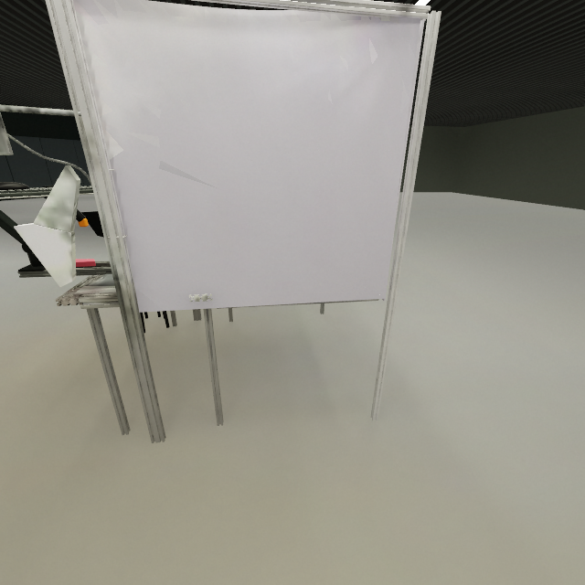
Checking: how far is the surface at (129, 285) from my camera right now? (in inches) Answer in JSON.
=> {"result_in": 45.3}
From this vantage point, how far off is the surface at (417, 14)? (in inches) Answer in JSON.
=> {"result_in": 38.1}
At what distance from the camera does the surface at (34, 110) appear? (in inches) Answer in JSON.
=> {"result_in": 34.2}
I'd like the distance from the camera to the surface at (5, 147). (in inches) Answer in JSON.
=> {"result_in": 32.6}
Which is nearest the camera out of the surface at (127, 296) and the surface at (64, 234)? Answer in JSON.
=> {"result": "surface at (64, 234)"}
